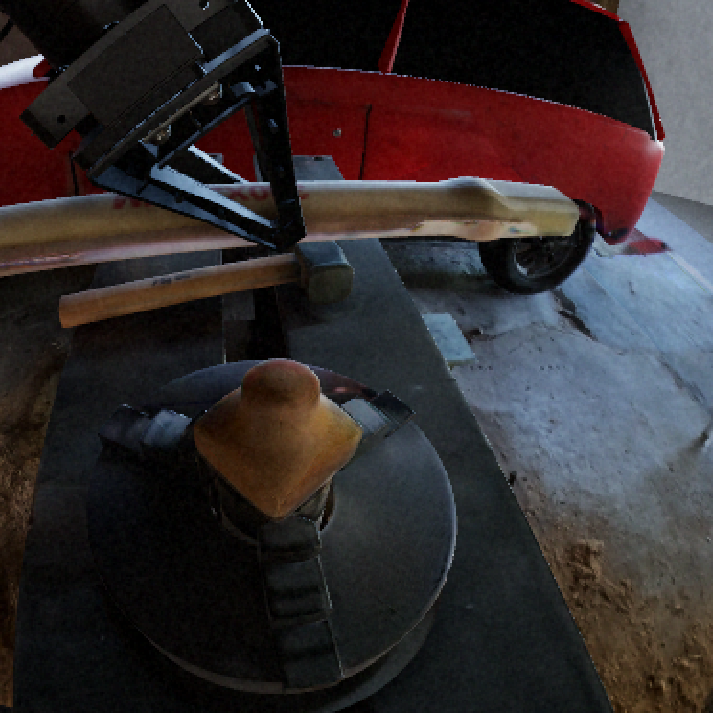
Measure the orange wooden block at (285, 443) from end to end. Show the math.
Physical span: about 5.1 cm
Edges: (233, 391), (324, 482)
Apparent span = sqrt((324 - 233)^2 + (482 - 391)^2) = 129 px
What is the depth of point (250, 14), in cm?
11.0
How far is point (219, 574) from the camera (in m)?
0.174
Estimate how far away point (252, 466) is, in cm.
16.1
